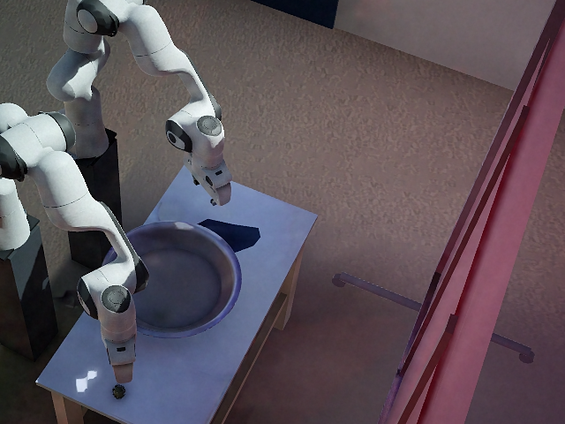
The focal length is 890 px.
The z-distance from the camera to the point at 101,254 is 3.2 m.
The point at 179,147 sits 2.5 m from the camera.
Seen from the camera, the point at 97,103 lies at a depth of 2.7 m.
